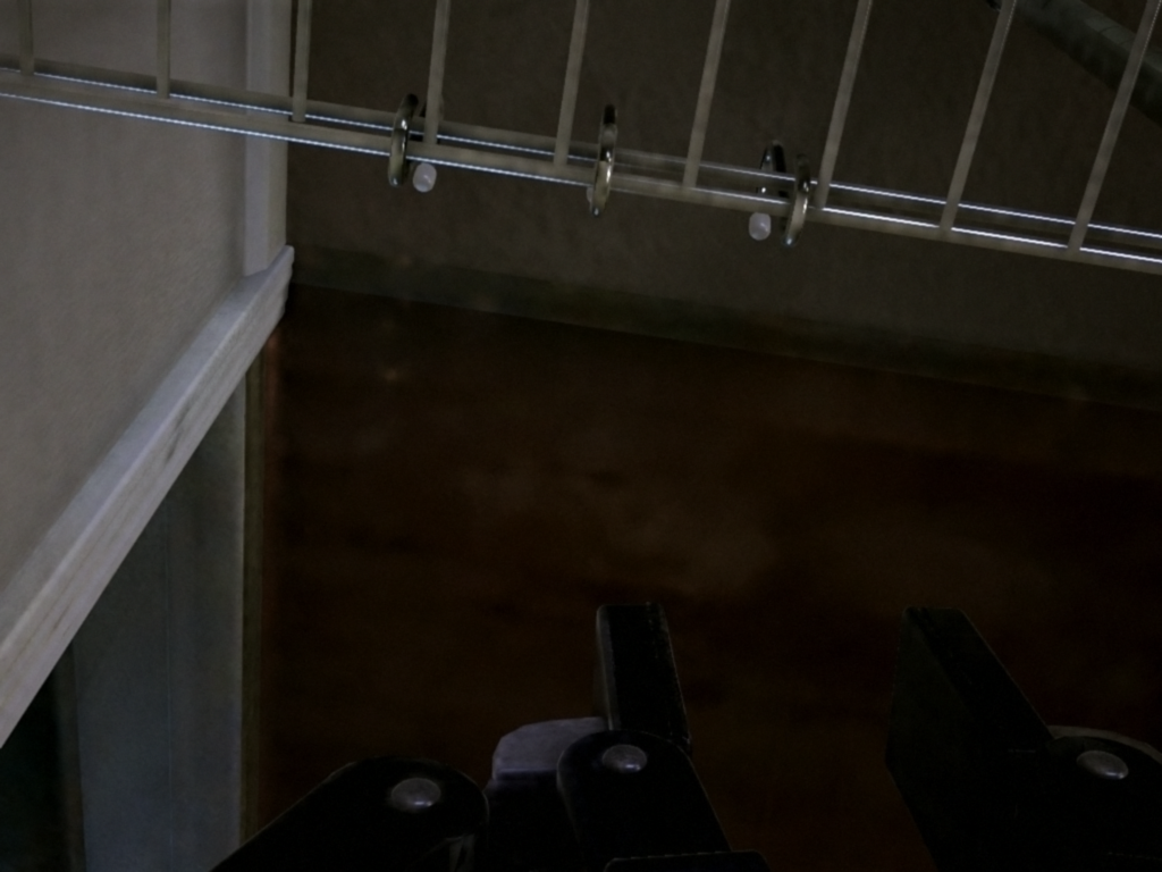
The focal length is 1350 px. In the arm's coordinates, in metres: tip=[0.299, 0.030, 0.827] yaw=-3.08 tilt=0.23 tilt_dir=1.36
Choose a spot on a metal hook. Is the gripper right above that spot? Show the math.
Metal hook: pixel (398, 149)
Going straight down, the gripper lands: above the picture
Offset right in the picture ≈ -0.073 m
Offset up in the picture ≈ 0.019 m, after correcting for the viewing angle (in raw pixels, the point is below the landing spot)
Picture right, in the arm's axes = (cos(yaw), sin(yaw)) = (cos(-3.08), sin(-3.08)) = (-0.998, -0.062)
Picture up, in the arm's axes = (-sin(yaw), cos(yaw)) = (0.062, -0.998)
Move = offset right * picture right + offset up * picture up = -0.073 * (-0.998, -0.062) + 0.019 * (0.062, -0.998) = (0.074, -0.014) m
Goal = tip + move = (0.299, 0.030) + (0.074, -0.014) = (0.373, 0.016) m
Distance to move = sqrt(0.074^2 + (-0.014)^2) = 0.075 m
Lined up (within 0.02 m)? 0.075 >= 0.02, so no
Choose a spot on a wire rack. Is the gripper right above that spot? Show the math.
Wire rack: pixel (1133, 63)
Going straight down, the gripper lands: above the picture
Offset right in the picture ≈ 0.087 m
Offset up in the picture ≈ 0.046 m, after correcting for the viewing angle (in raw pixels, the point is below the landing spot)
Picture right, in the arm's axes = (cos(yaw), sin(yaw)) = (cos(-3.08), sin(-3.08)) = (-0.998, -0.062)
Picture up, in the arm's axes = (-sin(yaw), cos(yaw)) = (0.062, -0.998)
Move = offset right * picture right + offset up * picture up = 0.087 * (-0.998, -0.062) + 0.046 * (0.062, -0.998) = (-0.084, -0.051) m
Goal = tip + move = (0.299, 0.030) + (-0.084, -0.051) = (0.215, -0.021) m
Distance to move = sqrt((-0.084)^2 + (-0.051)^2) = 0.098 m
Lined up (within 0.02 m)? 0.098 >= 0.02, so no
